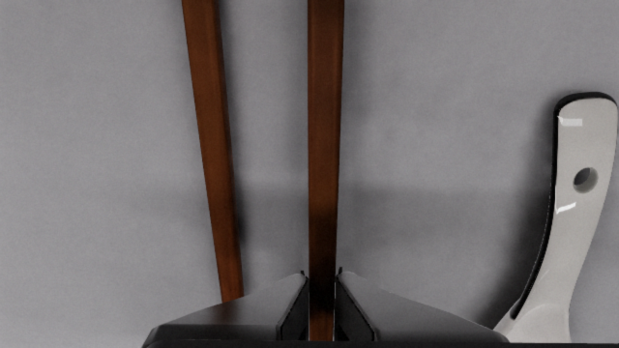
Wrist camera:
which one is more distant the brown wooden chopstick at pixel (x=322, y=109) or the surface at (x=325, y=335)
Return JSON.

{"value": "surface at (x=325, y=335)"}

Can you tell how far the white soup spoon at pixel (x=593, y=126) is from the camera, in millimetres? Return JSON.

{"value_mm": 137}

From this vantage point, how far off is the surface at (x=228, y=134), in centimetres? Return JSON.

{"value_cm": 14.2}

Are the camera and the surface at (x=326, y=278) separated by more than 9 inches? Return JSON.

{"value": false}

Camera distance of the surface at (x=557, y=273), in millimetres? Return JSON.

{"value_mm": 155}

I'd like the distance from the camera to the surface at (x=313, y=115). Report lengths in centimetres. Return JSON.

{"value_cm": 12.1}

